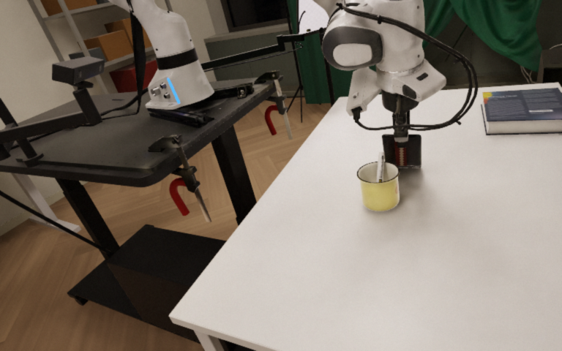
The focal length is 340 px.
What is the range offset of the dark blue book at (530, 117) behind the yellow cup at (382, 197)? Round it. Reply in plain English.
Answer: Depth-wise, the dark blue book at (530, 117) exceeds the yellow cup at (382, 197) by 16 centimeters.
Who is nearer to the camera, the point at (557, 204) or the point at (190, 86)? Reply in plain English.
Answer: For the point at (557, 204) versus the point at (190, 86), closer to the camera is the point at (557, 204).
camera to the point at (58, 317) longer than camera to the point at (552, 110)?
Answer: yes
